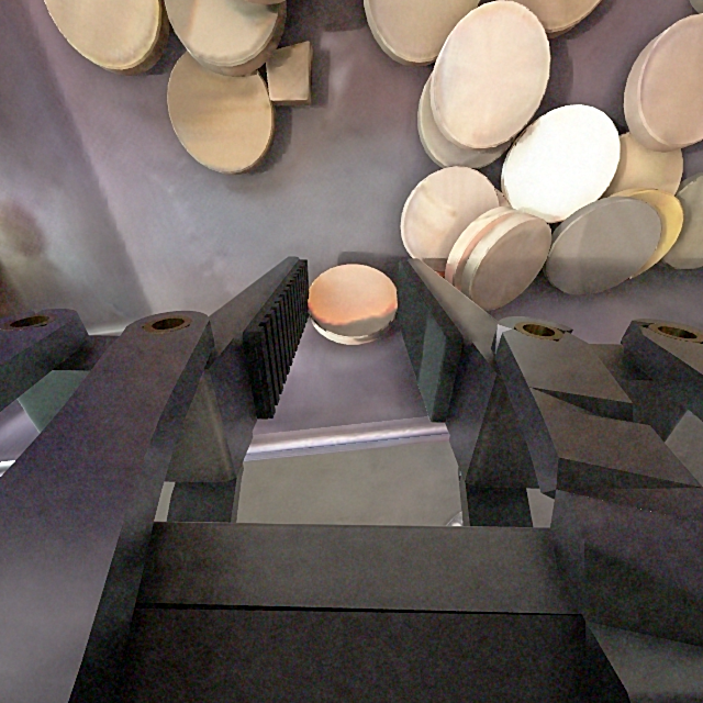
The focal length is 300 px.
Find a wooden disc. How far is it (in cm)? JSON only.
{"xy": [359, 296], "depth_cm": 11.2}
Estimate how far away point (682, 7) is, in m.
0.09
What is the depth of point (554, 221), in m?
0.11
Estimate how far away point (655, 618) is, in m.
0.01
